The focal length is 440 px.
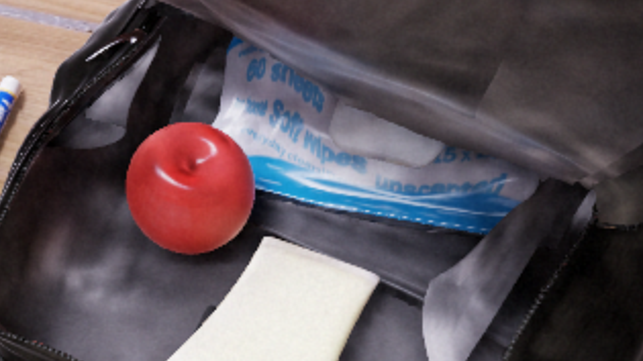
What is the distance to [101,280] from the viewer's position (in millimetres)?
256

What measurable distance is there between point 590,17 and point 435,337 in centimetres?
14.5

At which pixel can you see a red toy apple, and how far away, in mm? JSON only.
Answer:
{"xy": [194, 184], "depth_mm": 224}

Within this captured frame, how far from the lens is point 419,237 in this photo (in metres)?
0.288

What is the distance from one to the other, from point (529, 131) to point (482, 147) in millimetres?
86

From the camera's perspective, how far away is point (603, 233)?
0.781ft

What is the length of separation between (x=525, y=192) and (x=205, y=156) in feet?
0.575

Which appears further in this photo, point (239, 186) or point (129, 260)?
point (129, 260)

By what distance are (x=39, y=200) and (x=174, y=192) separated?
0.095 m

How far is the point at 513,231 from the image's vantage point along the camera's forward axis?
0.252m

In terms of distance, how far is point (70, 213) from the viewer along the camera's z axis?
10.47 inches

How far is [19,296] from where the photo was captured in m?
0.211

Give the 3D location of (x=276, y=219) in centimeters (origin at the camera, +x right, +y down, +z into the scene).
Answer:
(-3.4, 2.9, 29.4)

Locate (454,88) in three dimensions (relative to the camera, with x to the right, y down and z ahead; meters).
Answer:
(0.047, -0.032, 0.189)

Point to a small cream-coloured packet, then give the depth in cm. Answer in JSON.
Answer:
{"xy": [297, 294], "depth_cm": 22.7}

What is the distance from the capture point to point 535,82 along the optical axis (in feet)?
0.540

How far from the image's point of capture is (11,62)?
17.53 inches
